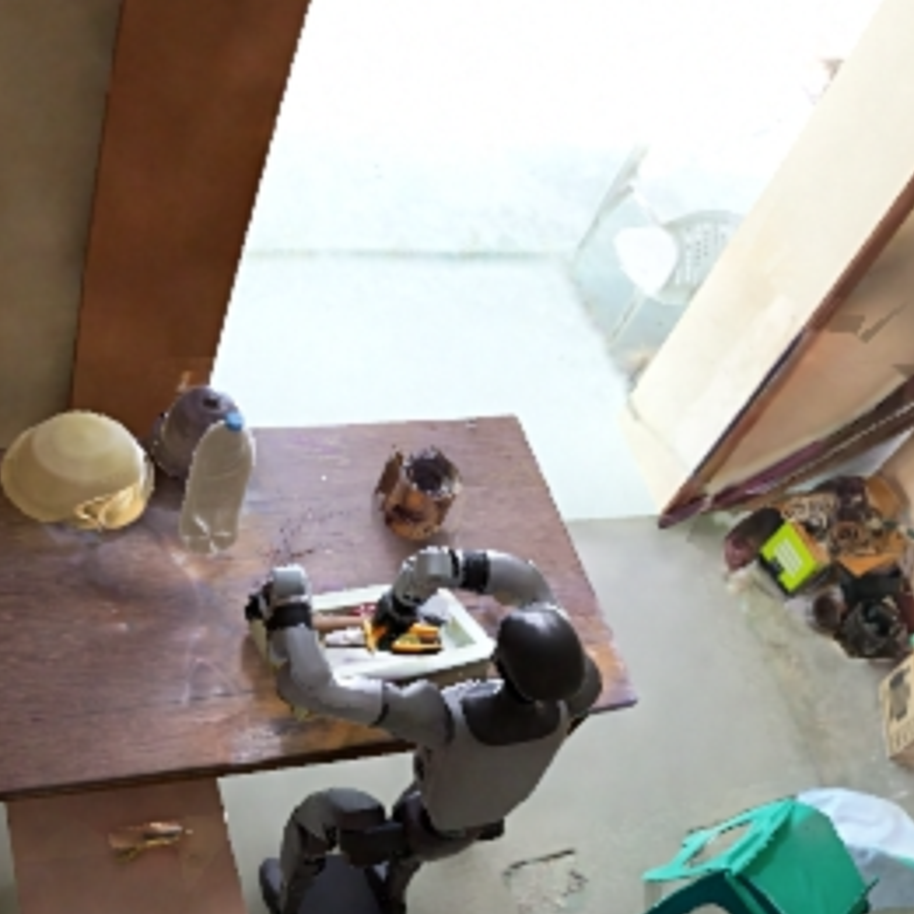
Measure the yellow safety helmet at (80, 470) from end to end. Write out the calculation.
Physical span ≈ 27.6 cm
Edges: (7, 453), (153, 487)
Span in pixels = √((153 − 7)² + (487 − 453)²) = 150 px
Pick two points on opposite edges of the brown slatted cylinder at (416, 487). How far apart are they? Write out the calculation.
Physical span ≈ 17.7 cm
Edges: (395, 531), (436, 448)
Span in pixels = √((436 − 395)² + (531 − 448)²) = 93 px
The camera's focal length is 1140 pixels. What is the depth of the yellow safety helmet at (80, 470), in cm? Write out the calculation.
Distance from the camera = focal length × physical span / span in pixels = 1140 × 27.6 / 150 = 209.8 cm
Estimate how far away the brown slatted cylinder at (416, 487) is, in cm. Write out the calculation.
Distance from the camera = focal length × physical span / span in pixels = 1140 × 17.7 / 93 = 217.0 cm
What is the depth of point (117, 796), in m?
1.982
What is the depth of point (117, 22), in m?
1.643
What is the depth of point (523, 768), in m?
1.722
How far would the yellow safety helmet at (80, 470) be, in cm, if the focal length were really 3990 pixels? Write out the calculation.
Distance from the camera = focal length × physical span / span in pixels = 3990 × 27.6 / 150 = 734.2 cm
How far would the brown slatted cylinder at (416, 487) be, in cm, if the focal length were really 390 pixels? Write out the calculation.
Distance from the camera = focal length × physical span / span in pixels = 390 × 17.7 / 93 = 74.2 cm
